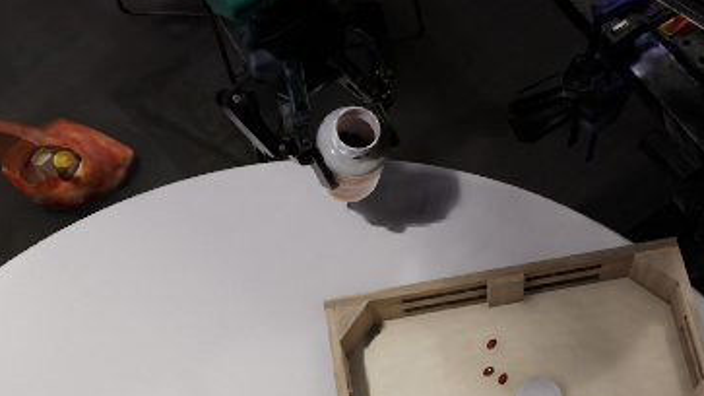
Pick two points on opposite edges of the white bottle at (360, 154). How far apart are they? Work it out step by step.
Real size ≈ 4.9 cm
Edge pixels: (322, 152), (387, 156)
Size in the image = √((387 - 322)² + (156 - 152)²) = 65 px
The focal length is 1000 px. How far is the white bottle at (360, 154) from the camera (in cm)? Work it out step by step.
Distance = focal length · real size / size in the image = 1000 · 4.9 / 65 = 75.4 cm
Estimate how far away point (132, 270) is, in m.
0.894
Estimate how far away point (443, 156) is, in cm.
214.8
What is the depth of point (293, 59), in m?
0.717
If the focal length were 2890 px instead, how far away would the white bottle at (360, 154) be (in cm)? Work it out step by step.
Distance = focal length · real size / size in the image = 2890 · 4.9 / 65 = 217.9 cm
